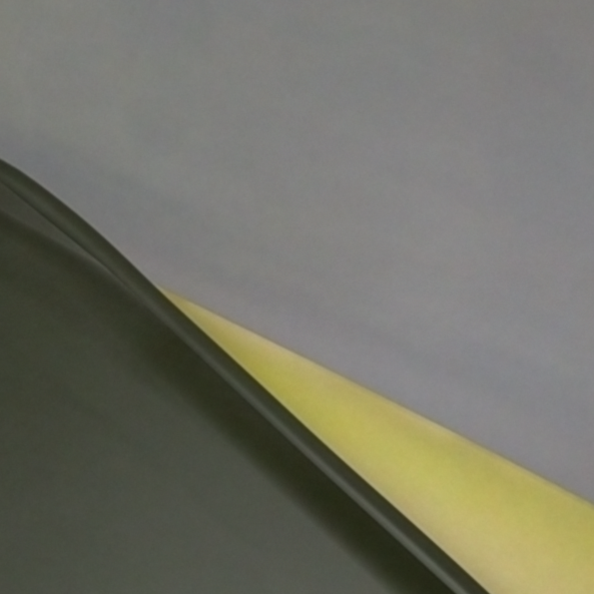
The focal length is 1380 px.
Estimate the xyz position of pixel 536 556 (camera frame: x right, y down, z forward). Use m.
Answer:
(0.028, 0.031, 0.161)

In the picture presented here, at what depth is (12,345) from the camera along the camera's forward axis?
14.3 centimetres

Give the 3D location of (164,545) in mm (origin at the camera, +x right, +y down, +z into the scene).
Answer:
(-13, 24, 133)

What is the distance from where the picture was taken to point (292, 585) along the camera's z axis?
0.131 m

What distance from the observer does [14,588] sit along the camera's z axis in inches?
5.17

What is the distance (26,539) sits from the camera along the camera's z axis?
134mm

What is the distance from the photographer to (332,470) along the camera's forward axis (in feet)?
0.447

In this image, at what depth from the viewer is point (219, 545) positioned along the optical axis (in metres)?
0.133

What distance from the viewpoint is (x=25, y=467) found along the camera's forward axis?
0.449 ft

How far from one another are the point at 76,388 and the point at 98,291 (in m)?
0.011

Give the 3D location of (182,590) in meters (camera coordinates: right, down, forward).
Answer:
(-0.011, 0.028, 0.131)

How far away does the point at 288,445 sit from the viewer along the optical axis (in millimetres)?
137

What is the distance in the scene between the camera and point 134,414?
139 mm
